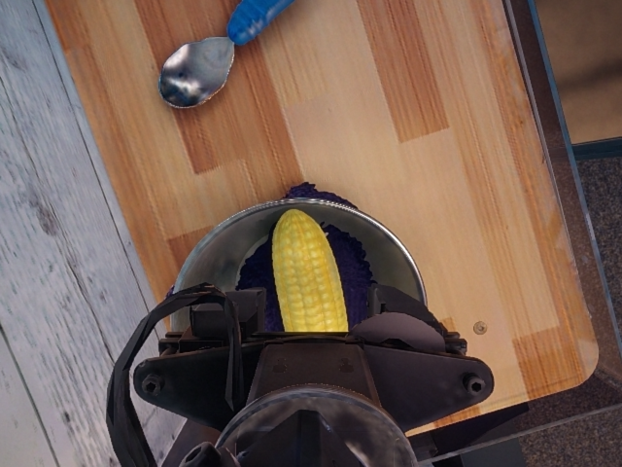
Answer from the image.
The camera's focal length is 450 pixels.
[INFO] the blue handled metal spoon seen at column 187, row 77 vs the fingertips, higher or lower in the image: higher
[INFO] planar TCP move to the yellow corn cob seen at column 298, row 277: left: 0.7 cm, up: 0.8 cm
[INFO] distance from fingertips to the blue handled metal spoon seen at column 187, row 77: 15.2 cm
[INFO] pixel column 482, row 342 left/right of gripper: right
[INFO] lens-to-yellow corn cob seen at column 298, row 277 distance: 21.4 cm
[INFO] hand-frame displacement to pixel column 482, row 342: right: 10.2 cm, down: 4.3 cm, forward: 7.6 cm
